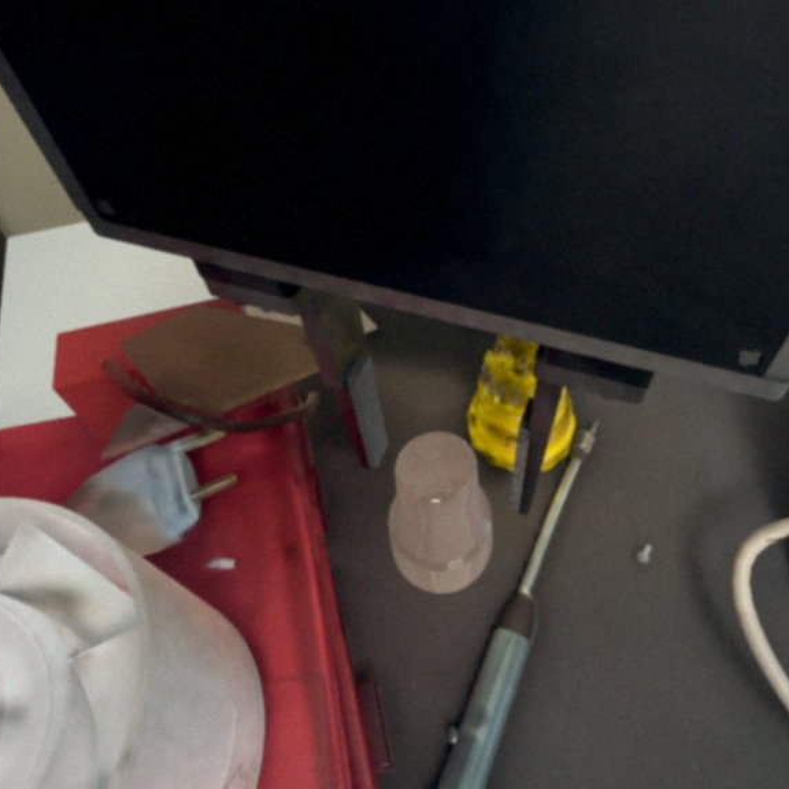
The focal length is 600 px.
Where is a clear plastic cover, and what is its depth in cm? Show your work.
Pixel: (430, 559)
Edge pixels: (389, 512), (491, 512)
Apparent size = 491 - 389 = 102 px
True size: about 4.3 cm
Depth = focal length * true size / apparent size = 600 * 4.3 / 102 = 25.3 cm
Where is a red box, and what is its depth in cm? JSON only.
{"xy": [223, 374], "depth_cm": 21.9}
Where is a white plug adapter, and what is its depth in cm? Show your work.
Pixel: (158, 477)
Edge pixels: (131, 452), (184, 538)
Apparent size = sqrt((184 - 131)^2 + (538 - 452)^2) = 101 px
True size: about 3.6 cm
Depth = focal length * true size / apparent size = 600 * 3.6 / 101 = 21.4 cm
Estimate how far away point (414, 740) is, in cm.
22.2
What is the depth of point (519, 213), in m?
0.101
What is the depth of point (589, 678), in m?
0.236
